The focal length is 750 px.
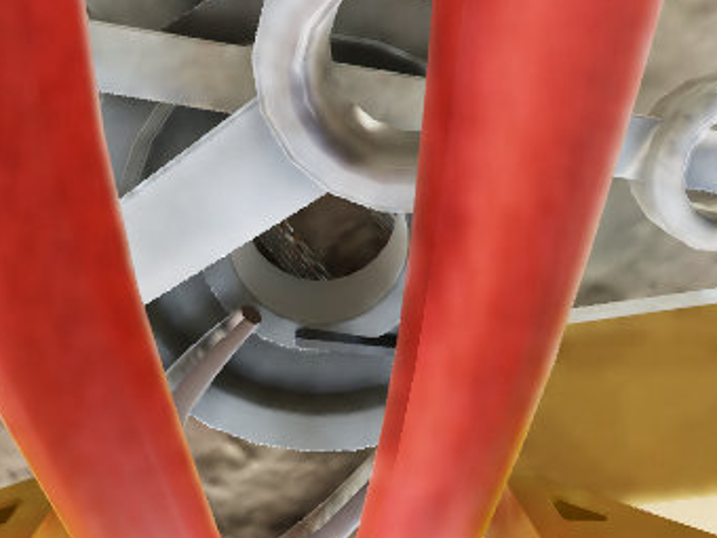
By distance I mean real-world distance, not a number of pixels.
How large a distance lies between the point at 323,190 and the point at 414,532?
0.074 meters

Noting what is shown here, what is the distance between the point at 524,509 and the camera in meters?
0.082

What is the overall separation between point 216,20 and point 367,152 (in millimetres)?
58

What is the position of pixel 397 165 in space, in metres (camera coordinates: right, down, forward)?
(0.007, -0.018, 0.133)

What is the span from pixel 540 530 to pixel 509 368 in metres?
0.023

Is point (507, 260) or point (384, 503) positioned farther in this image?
point (384, 503)

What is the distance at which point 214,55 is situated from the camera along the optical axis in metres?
0.157

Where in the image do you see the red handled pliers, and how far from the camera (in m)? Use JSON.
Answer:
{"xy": [91, 406], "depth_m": 0.058}

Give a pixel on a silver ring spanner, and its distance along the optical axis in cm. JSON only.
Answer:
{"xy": [300, 163], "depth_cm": 13.4}

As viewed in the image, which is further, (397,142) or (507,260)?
(397,142)

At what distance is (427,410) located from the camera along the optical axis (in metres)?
0.069

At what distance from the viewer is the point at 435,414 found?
0.225ft

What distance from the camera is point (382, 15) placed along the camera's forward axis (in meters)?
0.167

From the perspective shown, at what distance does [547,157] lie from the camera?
0.161 ft

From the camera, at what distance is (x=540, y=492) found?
8.6cm

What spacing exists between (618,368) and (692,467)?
0.027 meters

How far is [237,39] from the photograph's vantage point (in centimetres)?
16.7

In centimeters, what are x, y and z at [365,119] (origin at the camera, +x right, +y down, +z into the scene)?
(0.1, -2.9, 14.3)

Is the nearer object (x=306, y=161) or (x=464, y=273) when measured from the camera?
(x=464, y=273)
